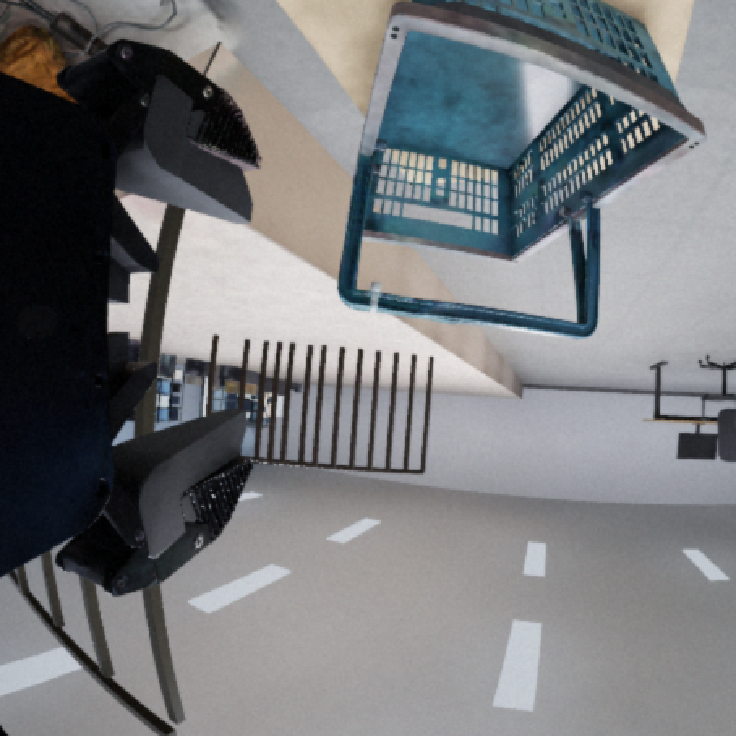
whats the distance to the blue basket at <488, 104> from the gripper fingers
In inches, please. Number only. 12.6
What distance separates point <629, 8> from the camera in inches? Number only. 7.6
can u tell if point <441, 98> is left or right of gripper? right
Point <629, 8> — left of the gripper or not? No.
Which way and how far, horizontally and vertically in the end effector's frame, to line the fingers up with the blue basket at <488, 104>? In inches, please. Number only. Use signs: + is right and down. 5.1, -8.5
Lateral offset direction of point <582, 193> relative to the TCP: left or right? right
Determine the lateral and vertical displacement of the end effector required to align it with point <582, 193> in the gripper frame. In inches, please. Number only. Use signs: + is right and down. 7.9, -4.2
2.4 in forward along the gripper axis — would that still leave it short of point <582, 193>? Yes.
